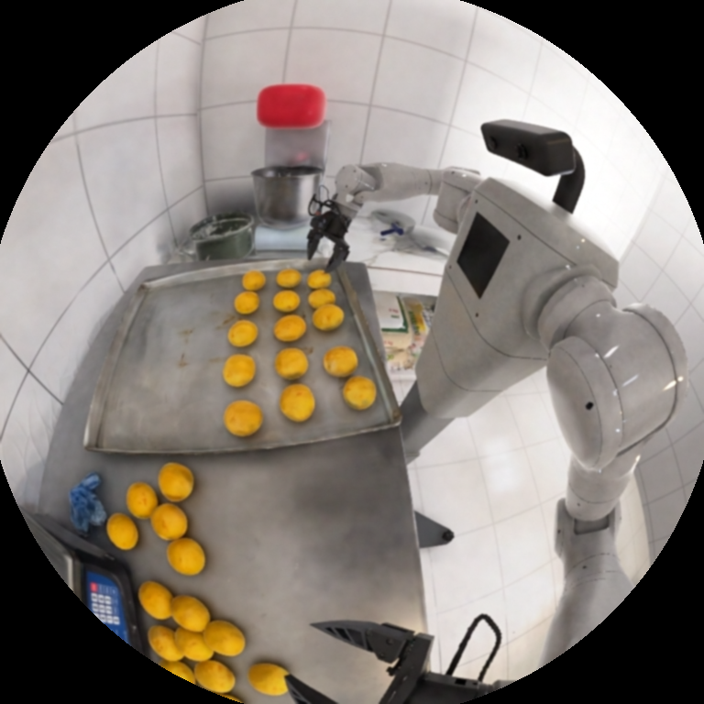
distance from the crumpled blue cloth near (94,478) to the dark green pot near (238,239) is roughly 94 centimeters
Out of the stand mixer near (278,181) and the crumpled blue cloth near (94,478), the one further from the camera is the stand mixer.
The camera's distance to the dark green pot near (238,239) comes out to 89 centimeters.
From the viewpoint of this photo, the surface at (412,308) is 176 centimeters away.
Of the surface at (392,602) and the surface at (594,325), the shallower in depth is the surface at (594,325).
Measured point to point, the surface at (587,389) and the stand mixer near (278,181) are 101 centimeters apart.
